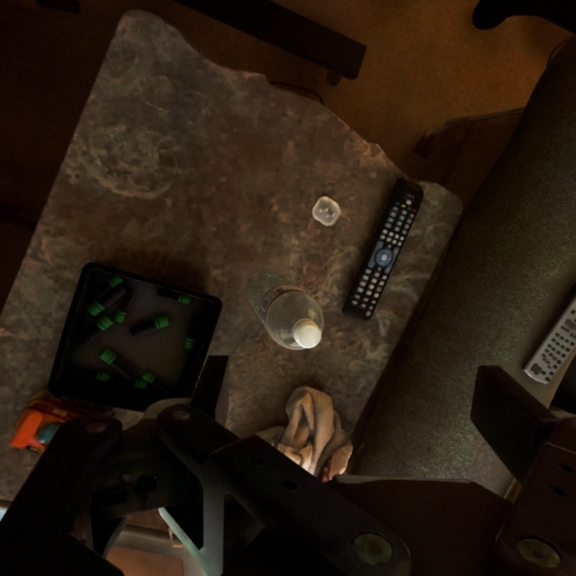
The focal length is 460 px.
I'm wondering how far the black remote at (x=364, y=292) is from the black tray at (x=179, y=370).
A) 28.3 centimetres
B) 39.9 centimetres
A)
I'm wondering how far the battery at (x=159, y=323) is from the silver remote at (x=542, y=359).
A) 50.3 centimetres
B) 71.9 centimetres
A)
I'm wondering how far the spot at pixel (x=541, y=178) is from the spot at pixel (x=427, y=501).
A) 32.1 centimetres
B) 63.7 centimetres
B)
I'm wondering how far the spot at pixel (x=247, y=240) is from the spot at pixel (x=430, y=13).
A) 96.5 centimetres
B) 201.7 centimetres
A)
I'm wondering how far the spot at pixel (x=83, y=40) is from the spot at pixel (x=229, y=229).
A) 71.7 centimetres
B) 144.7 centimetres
A)
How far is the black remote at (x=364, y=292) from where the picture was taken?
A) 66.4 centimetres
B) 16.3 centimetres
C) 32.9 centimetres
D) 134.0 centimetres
A)
